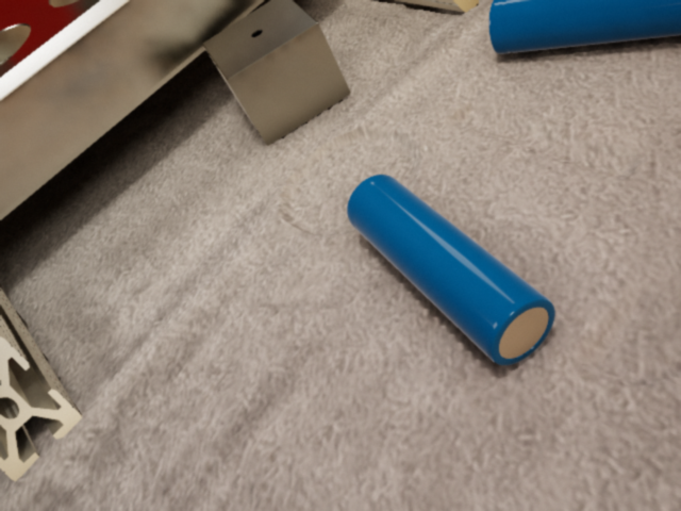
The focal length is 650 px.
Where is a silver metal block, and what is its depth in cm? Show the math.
Location: (305, 82)
Edges: (248, 14), (312, 117)
Size in the image = √((312 − 248)² + (117 − 14)²) = 121 px
Actual size ≈ 4.8 cm
Depth = focal length × actual size / size in the image = 650 × 4.8 / 121 = 25.8 cm
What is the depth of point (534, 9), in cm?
20.6
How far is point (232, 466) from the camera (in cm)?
16.2
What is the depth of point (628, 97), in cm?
19.0
